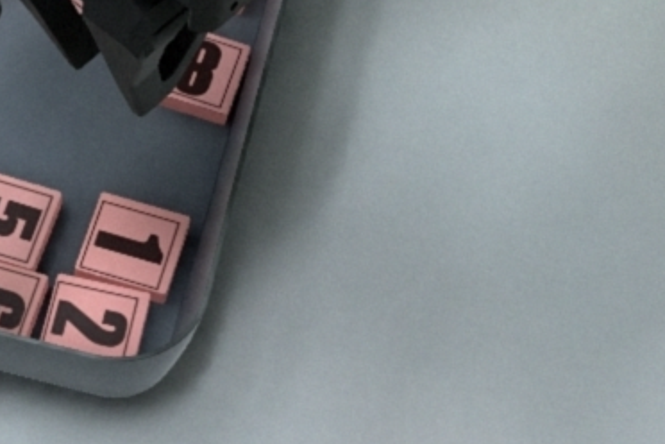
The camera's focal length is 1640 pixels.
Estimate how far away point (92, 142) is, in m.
0.545
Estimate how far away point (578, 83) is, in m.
0.569
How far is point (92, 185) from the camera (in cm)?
53.8
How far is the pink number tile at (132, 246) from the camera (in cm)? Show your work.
Real size ≈ 3.0 cm
Edges: (87, 232), (178, 261)
Apparent size = √((178 - 87)² + (261 - 232)²) = 96 px
Depth = focal length · real size / apparent size = 1640 · 3.0 / 96 = 51.2 cm
